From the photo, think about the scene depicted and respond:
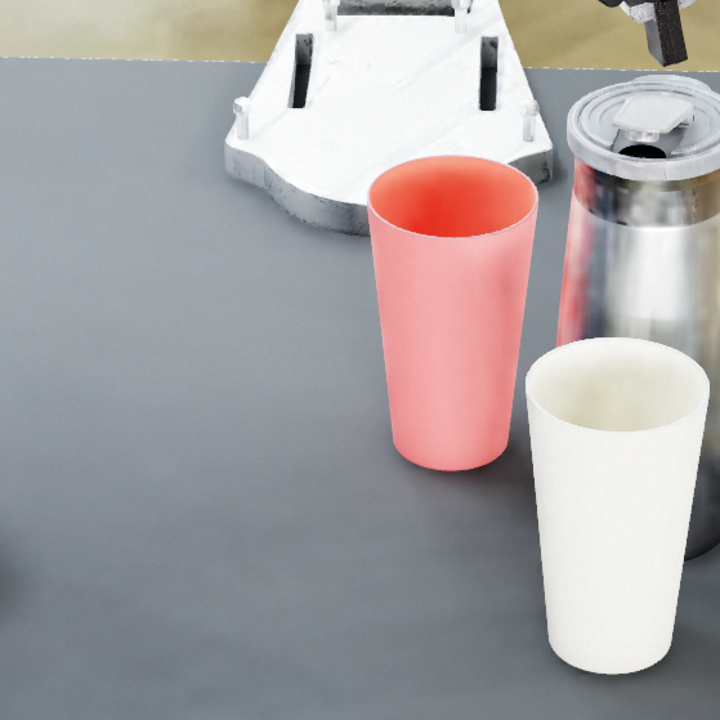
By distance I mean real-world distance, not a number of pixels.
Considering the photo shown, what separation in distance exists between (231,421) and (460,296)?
0.574 feet

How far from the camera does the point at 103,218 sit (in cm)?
278.1

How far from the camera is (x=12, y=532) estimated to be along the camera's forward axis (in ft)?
8.21

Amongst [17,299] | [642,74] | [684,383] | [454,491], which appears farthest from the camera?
[642,74]

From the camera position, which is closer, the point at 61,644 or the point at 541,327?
the point at 61,644

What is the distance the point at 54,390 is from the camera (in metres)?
2.62

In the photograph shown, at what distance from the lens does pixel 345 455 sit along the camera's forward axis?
8.419 feet

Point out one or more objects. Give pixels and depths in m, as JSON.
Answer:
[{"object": "white slab", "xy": [369, 95], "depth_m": 2.860}, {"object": "white cup", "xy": [624, 490], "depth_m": 2.326}, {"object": "red cup", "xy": [479, 229], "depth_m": 2.552}]

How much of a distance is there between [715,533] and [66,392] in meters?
0.37

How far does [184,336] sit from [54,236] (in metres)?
0.13

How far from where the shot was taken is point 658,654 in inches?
94.49

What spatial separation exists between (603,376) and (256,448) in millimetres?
255

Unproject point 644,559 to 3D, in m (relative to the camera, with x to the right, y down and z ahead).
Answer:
(0.137, 0.096, 2.354)

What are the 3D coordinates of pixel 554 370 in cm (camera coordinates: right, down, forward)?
(9.4, 0.5, 237.4)

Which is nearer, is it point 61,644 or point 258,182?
point 61,644

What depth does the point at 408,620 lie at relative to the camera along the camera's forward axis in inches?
95.90

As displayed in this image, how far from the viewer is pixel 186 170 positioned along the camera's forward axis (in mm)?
2828

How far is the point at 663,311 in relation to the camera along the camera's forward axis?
7.870ft
